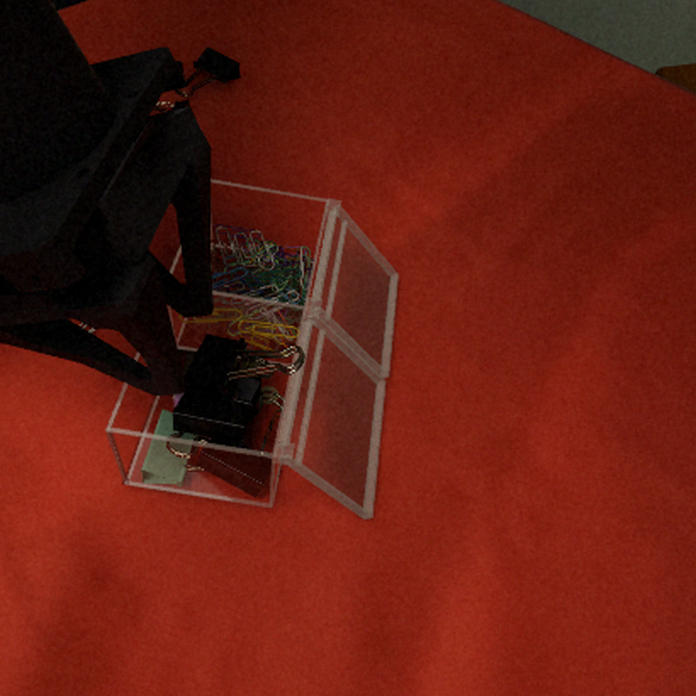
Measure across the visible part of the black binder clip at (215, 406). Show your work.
True span ≈ 3.1 cm
Endpoints: (180, 399), (249, 413)
Apparent span = √((249 − 180)² + (413 − 399)²) = 70 px
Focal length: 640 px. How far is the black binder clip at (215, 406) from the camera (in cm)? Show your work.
Distance = focal length × true span ÷ apparent span = 640 × 3.1 ÷ 70 = 28.3 cm
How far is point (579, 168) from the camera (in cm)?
48.7
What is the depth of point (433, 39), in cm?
58.1
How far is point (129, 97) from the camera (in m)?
0.203
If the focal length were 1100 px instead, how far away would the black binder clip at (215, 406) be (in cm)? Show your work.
Distance = focal length × true span ÷ apparent span = 1100 × 3.1 ÷ 70 = 48.7 cm
